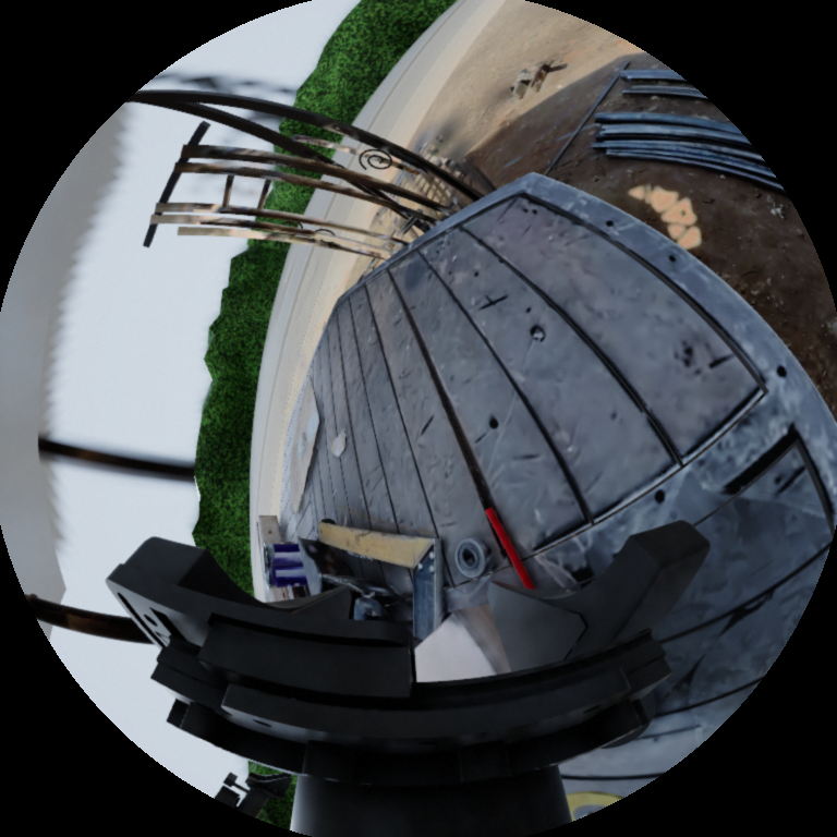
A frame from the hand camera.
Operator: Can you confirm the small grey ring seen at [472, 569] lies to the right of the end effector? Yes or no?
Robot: yes
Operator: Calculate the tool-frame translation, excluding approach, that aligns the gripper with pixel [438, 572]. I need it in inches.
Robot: 0.9 in right / 4.3 in down
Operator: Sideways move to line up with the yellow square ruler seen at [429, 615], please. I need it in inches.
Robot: 0.6 in right
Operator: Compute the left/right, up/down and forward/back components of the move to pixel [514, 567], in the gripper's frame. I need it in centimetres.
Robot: 7.8 cm right / 4.9 cm down / 5.7 cm forward
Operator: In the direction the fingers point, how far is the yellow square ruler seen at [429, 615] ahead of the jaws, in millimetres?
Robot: 88 mm
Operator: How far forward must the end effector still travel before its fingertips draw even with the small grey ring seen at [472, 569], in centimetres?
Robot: 8.2 cm
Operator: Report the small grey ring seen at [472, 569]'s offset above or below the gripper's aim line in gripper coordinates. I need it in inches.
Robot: 2.9 in down
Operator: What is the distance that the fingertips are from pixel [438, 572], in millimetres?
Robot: 160 mm
